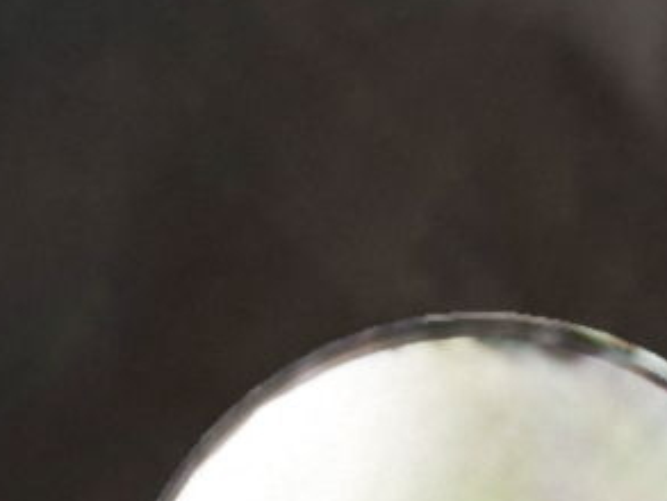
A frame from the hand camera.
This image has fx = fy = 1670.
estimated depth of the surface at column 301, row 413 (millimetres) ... 124
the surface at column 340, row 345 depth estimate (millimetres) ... 121
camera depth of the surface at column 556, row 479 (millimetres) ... 122
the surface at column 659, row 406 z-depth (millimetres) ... 122
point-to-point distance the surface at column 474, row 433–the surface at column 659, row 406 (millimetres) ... 14
